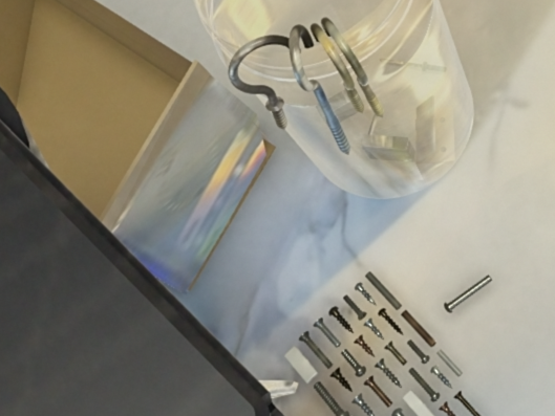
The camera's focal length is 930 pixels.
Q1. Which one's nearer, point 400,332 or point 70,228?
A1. point 70,228

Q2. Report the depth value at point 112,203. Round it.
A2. 44cm

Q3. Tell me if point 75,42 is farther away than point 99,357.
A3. yes

